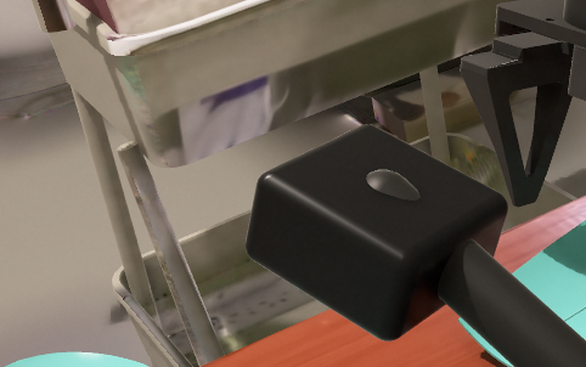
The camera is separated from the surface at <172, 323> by 47.5 in.
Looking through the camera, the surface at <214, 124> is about 35.0 in away.
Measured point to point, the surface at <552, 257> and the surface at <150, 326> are 19.9 in apart.
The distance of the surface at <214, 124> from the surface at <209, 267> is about 13.5 in.
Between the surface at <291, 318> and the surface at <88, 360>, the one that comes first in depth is the surface at <88, 360>.
